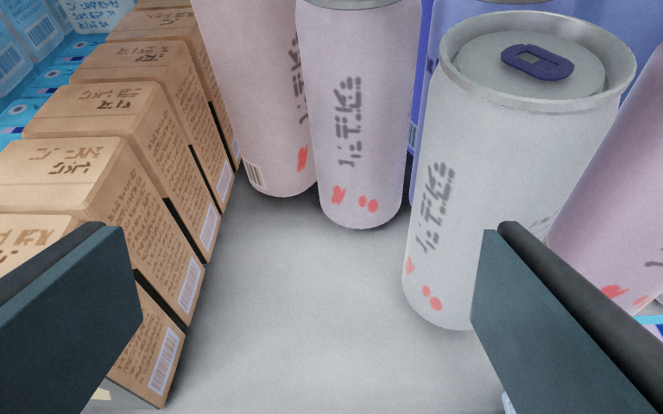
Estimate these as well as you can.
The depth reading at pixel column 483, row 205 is 12.4 cm.
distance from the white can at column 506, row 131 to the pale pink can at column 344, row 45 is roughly 7.6 cm
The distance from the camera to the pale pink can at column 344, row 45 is 15.0 cm.
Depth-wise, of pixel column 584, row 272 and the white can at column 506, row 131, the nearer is the white can at column 506, row 131.
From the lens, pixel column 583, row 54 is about 11.4 cm away.
